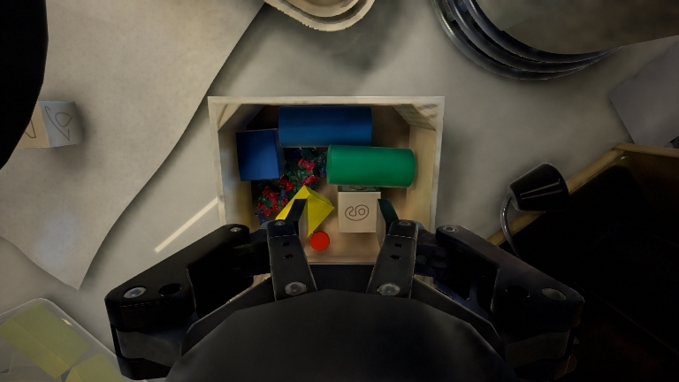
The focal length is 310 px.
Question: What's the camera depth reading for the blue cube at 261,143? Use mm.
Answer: 207 mm.

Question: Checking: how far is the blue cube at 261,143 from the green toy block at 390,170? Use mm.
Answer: 87 mm.

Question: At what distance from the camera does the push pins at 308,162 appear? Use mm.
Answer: 232 mm.

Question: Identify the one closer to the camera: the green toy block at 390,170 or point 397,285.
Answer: Point 397,285.

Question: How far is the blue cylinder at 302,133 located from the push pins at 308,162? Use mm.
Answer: 34 mm.

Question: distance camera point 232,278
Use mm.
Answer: 139 mm.

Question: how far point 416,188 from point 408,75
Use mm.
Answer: 84 mm.

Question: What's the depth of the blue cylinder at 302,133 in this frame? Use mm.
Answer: 203 mm.

